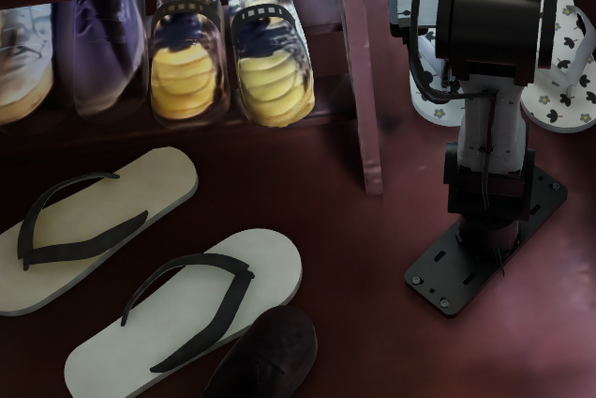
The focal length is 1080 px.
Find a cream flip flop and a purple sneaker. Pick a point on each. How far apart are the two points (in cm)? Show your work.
Cream flip flop: at (124, 209), depth ≈ 117.7 cm
Purple sneaker: at (122, 68), depth ≈ 112.4 cm
Offset across the image ≈ 15.5 cm
Depth offset = 117.7 - 112.4 = 5.3 cm
Total distance = √(offset across the image² + depth offset²) = √(15.5² + 5.3²) = 16.4 cm
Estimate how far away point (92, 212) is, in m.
1.176
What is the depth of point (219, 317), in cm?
106.2
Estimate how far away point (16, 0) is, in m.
0.884
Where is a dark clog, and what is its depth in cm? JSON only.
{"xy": [245, 377], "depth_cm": 104.3}
